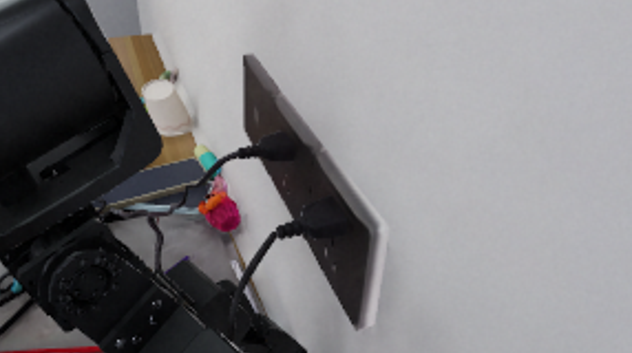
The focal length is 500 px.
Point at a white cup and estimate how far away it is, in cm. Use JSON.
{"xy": [164, 100], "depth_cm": 83.5}
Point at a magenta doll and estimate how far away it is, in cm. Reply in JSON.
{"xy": [226, 215], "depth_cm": 64.0}
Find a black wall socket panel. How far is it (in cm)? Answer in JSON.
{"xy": [345, 274], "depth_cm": 32.7}
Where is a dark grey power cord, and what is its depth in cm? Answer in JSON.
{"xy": [319, 212], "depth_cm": 31.7}
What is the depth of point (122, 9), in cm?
169.7
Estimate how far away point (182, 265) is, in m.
0.360
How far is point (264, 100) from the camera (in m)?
0.440
